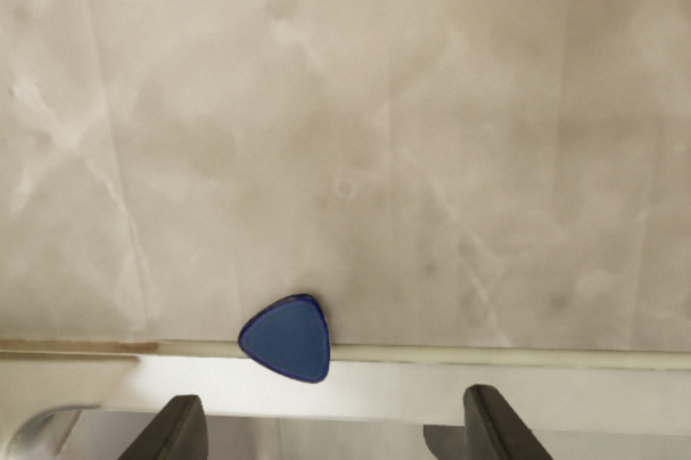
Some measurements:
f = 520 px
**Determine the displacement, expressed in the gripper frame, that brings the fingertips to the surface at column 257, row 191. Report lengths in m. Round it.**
0.02 meters left, 0.01 meters up and 0.06 meters forward

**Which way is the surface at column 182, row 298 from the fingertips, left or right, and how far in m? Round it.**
0.05 meters left

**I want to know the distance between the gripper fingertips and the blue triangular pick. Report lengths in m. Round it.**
0.06 meters

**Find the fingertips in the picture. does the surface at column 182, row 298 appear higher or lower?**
higher

